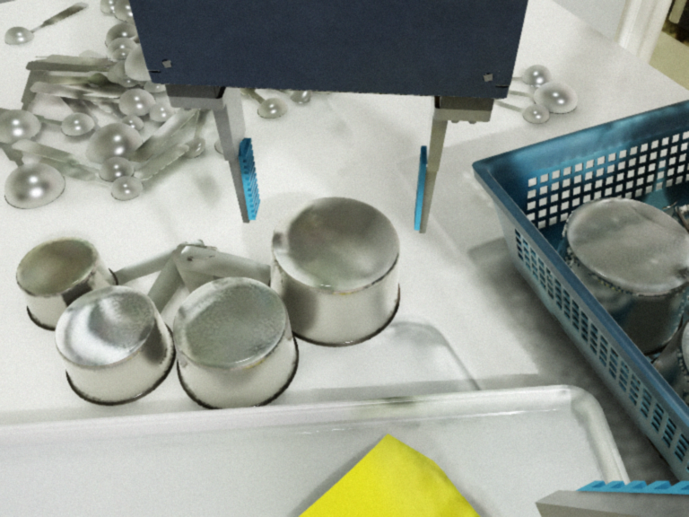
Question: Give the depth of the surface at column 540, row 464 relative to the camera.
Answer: 342 millimetres

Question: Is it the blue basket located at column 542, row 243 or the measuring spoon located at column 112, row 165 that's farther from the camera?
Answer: the measuring spoon

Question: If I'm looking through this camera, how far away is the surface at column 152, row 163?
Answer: 500 millimetres

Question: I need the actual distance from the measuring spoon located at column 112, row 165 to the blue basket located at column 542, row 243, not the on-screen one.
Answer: 332 millimetres

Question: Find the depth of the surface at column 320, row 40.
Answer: 265 millimetres

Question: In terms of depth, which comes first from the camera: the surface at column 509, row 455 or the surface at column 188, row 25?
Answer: the surface at column 188, row 25

